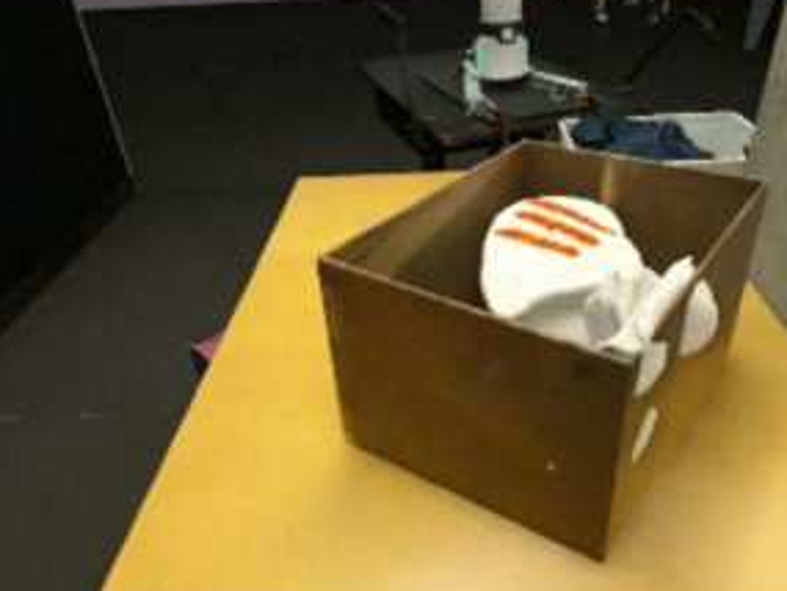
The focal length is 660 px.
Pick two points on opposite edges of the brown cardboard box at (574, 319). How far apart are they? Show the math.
True size ≈ 47.4 cm
Opposite edges: (374, 223), (709, 384)
Size in pixels = √((709 − 374)² + (384 − 223)²) = 372 px
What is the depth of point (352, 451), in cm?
86.6
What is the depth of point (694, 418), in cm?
88.9
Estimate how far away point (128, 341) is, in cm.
249.4
